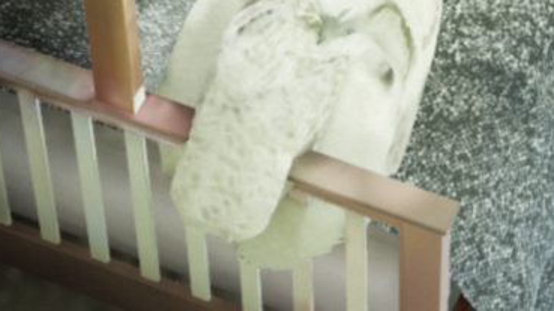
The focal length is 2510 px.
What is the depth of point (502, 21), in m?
4.430
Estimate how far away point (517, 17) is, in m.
4.445
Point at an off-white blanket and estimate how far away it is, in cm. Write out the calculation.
Location: (314, 27)
Edge pixels: (174, 45), (415, 116)
Size in the image = √((415 - 174)² + (116 - 45)²) = 251 px
Real size ≈ 42.7 cm
Distance = focal length · real size / size in the image = 2510 · 42.7 / 251 = 427.0 cm
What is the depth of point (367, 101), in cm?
410.6
